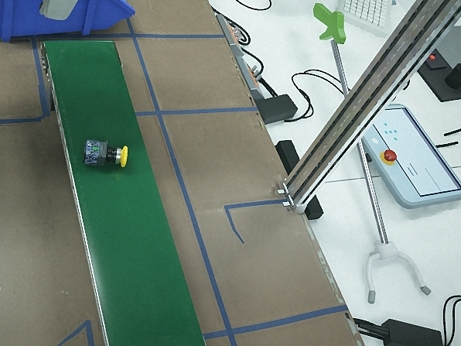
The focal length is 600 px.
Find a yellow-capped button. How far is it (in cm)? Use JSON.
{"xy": [93, 151], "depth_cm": 108.6}
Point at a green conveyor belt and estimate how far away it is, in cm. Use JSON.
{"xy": [126, 207], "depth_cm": 107.1}
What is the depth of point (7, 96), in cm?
124.5
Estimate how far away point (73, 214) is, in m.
1.113
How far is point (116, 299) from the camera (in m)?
0.958
